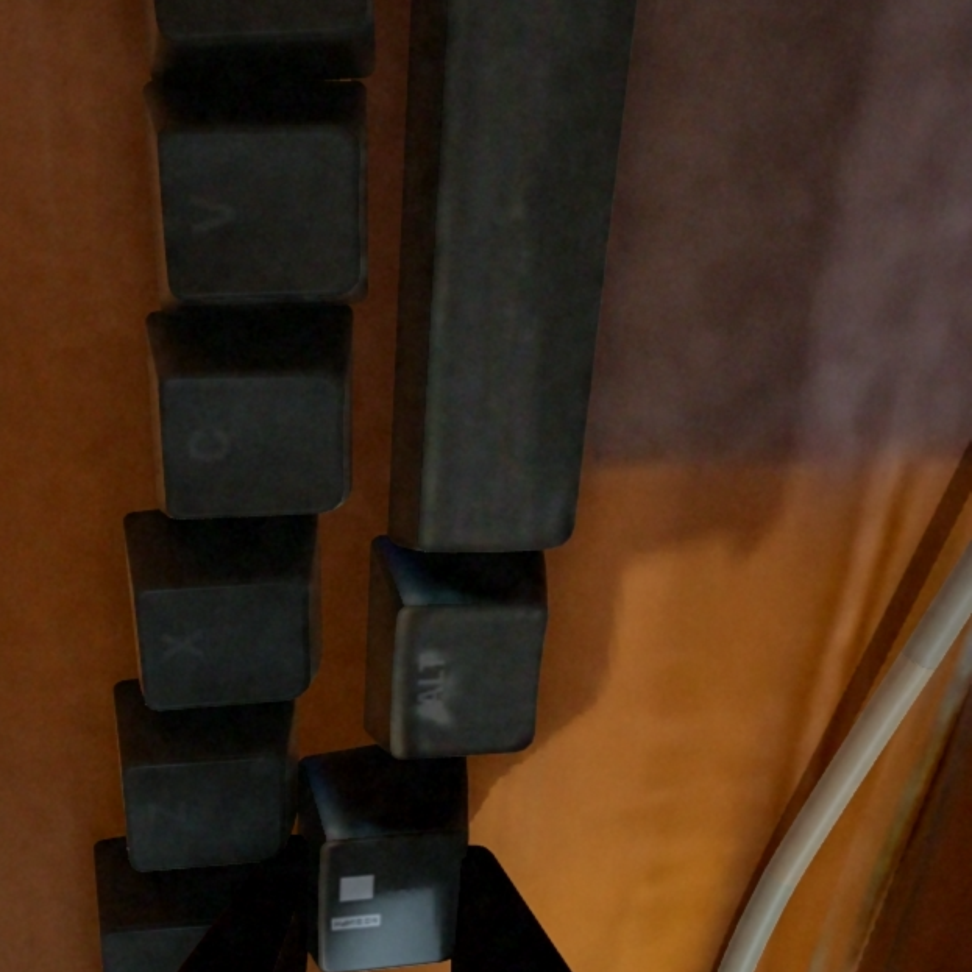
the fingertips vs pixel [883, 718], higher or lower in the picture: Lower.
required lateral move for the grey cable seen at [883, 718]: Right.
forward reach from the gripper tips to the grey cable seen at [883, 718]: 2.1 centimetres.
